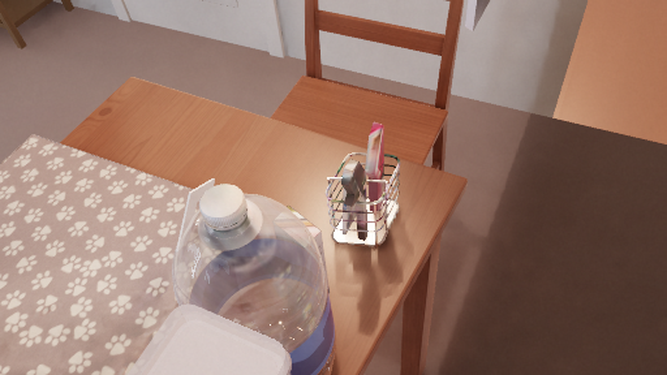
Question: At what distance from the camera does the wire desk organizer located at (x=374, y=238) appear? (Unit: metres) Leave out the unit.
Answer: 0.83

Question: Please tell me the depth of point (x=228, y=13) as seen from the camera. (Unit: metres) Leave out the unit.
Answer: 2.32

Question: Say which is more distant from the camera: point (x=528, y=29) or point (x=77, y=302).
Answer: point (x=528, y=29)

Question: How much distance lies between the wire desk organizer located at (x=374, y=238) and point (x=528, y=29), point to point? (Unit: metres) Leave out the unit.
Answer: 1.27

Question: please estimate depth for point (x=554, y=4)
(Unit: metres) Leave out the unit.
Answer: 1.70

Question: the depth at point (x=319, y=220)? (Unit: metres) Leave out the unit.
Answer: 0.86

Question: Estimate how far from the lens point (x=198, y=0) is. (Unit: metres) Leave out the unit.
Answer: 2.34

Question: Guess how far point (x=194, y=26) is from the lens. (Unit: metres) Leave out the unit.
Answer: 2.47

